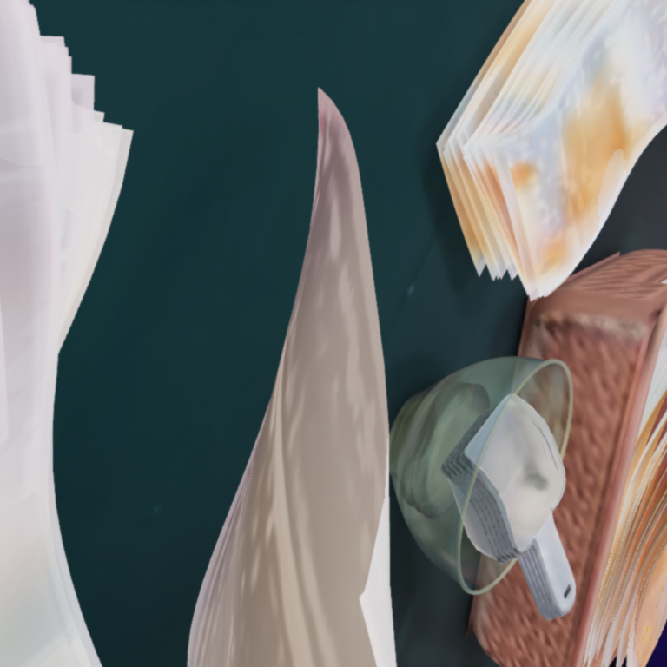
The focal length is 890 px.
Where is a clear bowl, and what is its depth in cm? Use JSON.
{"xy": [428, 483], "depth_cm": 40.9}
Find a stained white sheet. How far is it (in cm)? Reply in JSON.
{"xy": [633, 74], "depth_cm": 45.4}
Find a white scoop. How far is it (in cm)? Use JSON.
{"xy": [514, 481], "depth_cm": 47.3}
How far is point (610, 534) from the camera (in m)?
0.542
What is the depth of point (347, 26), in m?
0.334
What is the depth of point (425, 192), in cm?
41.8
